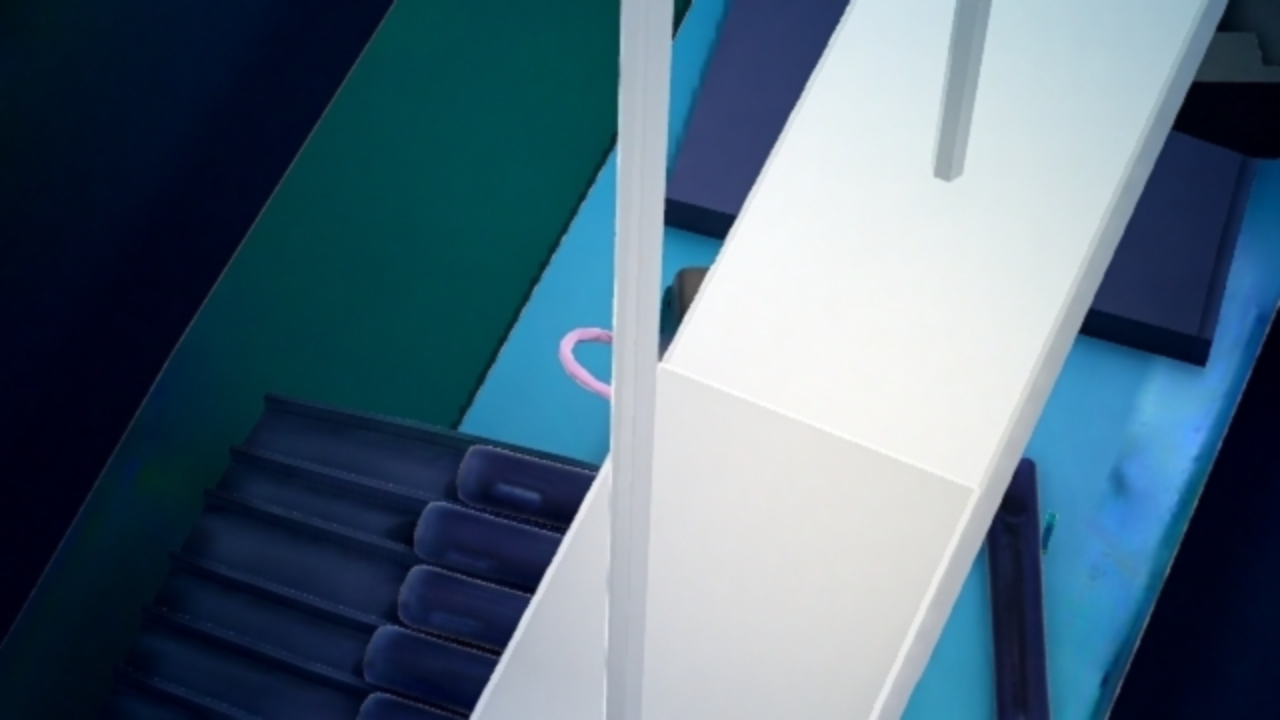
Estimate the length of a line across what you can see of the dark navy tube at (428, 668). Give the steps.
Real size ≈ 3.0 cm
Edge pixels: (419, 697), (437, 640)
Apparent size = sqrt((437 - 419)^2 + (697 - 640)^2) = 60 px
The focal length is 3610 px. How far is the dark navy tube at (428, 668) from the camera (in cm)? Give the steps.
Depth = focal length * real size / apparent size = 3610 * 3.0 / 60 = 180.5 cm
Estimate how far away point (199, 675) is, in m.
1.852
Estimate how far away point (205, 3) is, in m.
3.326
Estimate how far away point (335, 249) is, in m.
2.300
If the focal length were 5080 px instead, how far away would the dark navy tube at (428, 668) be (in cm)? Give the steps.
Depth = focal length * real size / apparent size = 5080 * 3.0 / 60 = 254.0 cm
